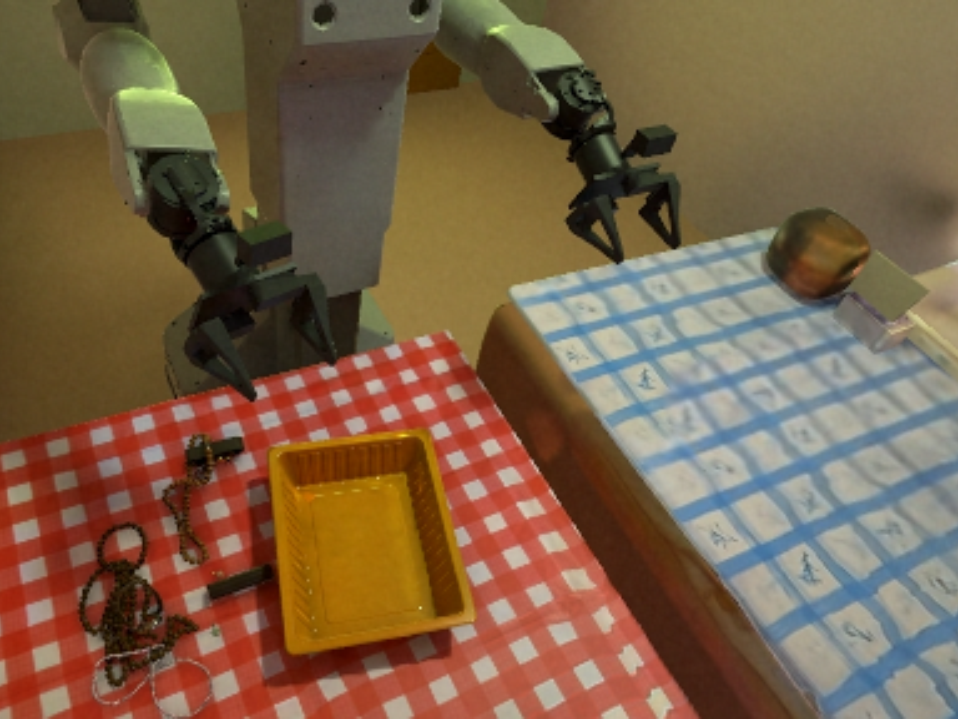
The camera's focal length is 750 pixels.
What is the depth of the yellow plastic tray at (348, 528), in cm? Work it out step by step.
Physical size ~ 20.2 cm
Edges: (277, 552), (451, 523)
Size in the image = sqrt((451 - 277)**2 + (552 - 523)**2) = 176 px
Depth = focal length * physical size / size in the image = 750 * 20.2 / 176 = 86.1 cm
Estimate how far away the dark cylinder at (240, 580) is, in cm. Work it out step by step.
Physical size ~ 7.4 cm
Edges: (207, 593), (271, 570)
Size in the image = sqrt((271 - 207)**2 + (593 - 570)**2) = 68 px
Depth = focal length * physical size / size in the image = 750 * 7.4 / 68 = 81.6 cm
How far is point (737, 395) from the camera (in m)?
1.509
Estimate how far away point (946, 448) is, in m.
1.486
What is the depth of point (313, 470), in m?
0.948
